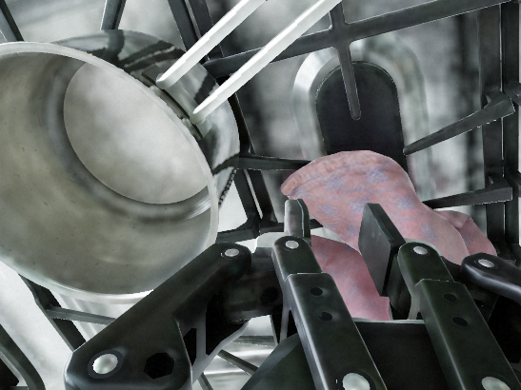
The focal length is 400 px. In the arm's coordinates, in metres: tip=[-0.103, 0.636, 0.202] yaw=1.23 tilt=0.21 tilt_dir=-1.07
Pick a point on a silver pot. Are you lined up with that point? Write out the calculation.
Silver pot: pixel (55, 202)
Where the gripper would land: (331, 92)
Error right in the image ≈ -0.208 m
Error up in the image ≈ -0.083 m
Image right, in the arm's axes = (cos(yaw), sin(yaw)) = (cos(1.23), sin(1.23)) = (0.334, 0.942)
Image up, in the arm's axes = (-sin(yaw), cos(yaw)) = (-0.942, 0.334)
Move = error right × image right + error up × image up = -0.208 × (0.334, 0.942) + (-0.083) × (-0.942, 0.334) = (0.009, -0.224) m
Target = tip + move = (-0.103, 0.636) + (0.009, -0.224) = (-0.094, 0.412) m
Distance to move = √(0.009² + (-0.224)²) = 0.224 m
Lined up (within 0.02 m)? 0.224 ≥ 0.02, so no
